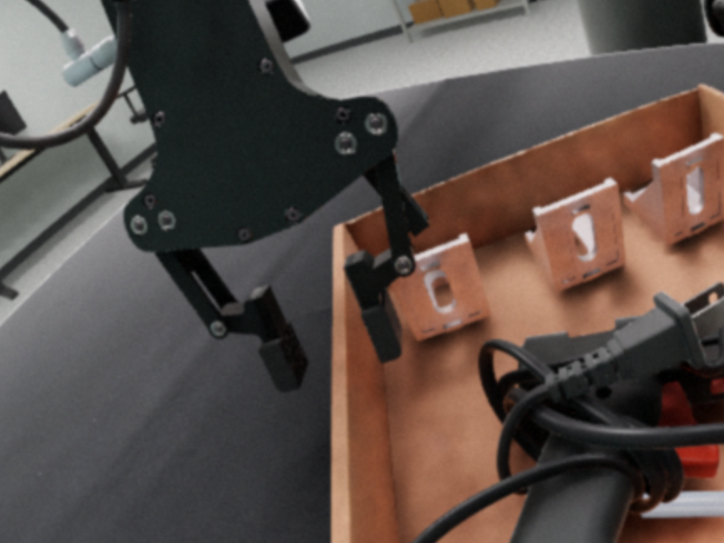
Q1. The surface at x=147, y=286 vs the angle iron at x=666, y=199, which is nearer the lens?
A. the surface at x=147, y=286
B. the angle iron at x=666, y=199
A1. B

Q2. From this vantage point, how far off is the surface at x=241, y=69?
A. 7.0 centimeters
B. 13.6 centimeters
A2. B

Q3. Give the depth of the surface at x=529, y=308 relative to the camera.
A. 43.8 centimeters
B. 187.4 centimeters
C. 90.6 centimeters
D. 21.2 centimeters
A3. D

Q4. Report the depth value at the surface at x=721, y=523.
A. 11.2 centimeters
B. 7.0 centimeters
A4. A

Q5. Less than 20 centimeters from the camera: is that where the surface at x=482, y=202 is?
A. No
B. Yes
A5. A

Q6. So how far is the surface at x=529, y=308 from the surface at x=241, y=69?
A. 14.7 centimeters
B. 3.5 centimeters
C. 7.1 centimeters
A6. A

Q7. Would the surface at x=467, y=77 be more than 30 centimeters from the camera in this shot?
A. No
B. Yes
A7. B

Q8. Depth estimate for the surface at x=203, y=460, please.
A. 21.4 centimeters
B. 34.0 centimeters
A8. A

